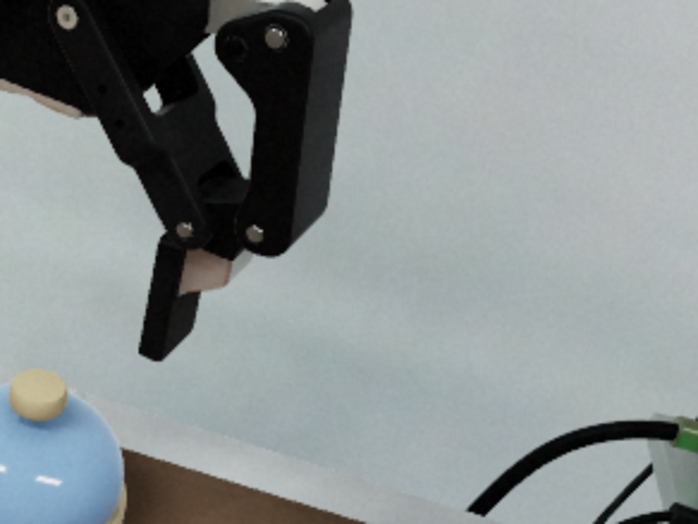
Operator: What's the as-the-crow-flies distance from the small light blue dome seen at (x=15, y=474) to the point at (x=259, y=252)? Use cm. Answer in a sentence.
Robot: Taking depth into account, the small light blue dome seen at (x=15, y=474) and the point at (x=259, y=252) are 11.2 centimetres apart.
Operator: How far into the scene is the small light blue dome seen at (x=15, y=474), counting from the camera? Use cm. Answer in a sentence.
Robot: The estimated depth of the small light blue dome seen at (x=15, y=474) from the camera is 34.5 centimetres.
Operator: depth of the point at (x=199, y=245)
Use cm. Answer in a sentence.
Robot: Relative to the camera, the point at (x=199, y=245) sits at a depth of 29.7 centimetres.
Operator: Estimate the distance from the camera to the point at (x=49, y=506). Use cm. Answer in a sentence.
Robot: Looking through the camera, the point at (x=49, y=506) is about 34.7 centimetres away.
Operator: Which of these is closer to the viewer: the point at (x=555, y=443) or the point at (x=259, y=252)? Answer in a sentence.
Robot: The point at (x=555, y=443) and the point at (x=259, y=252) differ in depth, and the closer of them is the point at (x=259, y=252).
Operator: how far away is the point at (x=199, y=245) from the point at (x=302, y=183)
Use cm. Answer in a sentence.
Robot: The point at (x=302, y=183) and the point at (x=199, y=245) sit about 3.1 centimetres from each other.
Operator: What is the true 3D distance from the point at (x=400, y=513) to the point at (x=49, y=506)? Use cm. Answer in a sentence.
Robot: The vector from the point at (x=400, y=513) to the point at (x=49, y=506) has a length of 14.6 centimetres.
